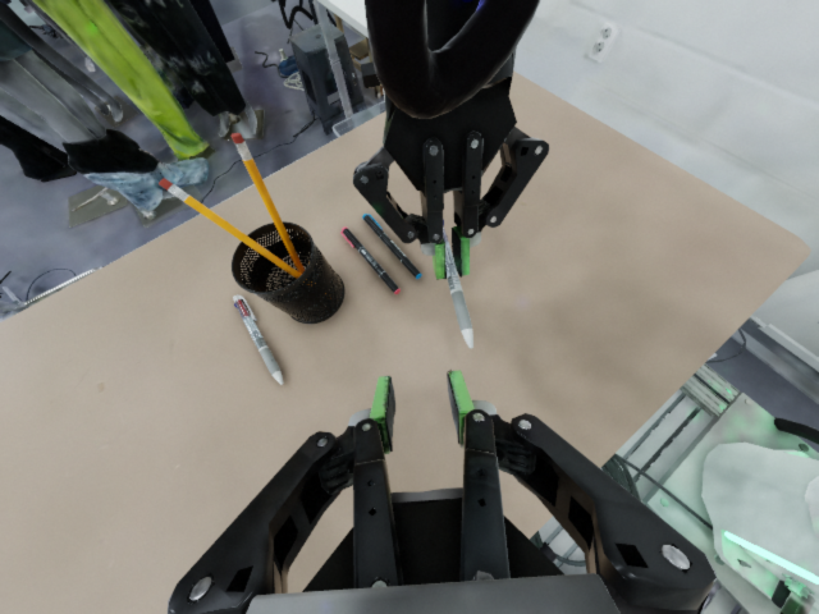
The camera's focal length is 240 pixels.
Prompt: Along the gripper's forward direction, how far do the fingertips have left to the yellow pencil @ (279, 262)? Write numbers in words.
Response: thirteen centimetres

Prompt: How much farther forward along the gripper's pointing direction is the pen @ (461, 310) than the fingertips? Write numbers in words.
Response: six centimetres

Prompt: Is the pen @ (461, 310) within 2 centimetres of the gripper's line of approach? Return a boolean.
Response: false

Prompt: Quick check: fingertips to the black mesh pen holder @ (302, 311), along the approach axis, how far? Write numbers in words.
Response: thirteen centimetres

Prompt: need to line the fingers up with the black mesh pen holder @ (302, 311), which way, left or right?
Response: left

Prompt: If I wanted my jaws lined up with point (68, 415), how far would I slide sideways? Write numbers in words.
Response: forty-two centimetres to the left

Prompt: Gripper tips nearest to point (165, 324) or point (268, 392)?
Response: point (268, 392)

